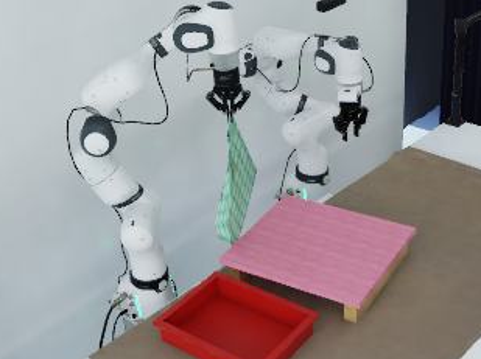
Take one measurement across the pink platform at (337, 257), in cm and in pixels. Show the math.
Real size ≈ 47.5 cm
Endpoints: (252, 226), (388, 276)
Apparent size = √((388 - 252)² + (276 - 226)²) = 145 px
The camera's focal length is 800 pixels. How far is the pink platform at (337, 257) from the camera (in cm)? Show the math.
Distance from the camera = focal length · real size / apparent size = 800 · 47.5 / 145 = 262.1 cm
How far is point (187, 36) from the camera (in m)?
2.16
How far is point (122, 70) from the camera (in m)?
2.21
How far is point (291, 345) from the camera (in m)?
2.22
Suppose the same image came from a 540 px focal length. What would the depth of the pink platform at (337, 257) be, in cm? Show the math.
Distance from the camera = focal length · real size / apparent size = 540 · 47.5 / 145 = 176.9 cm
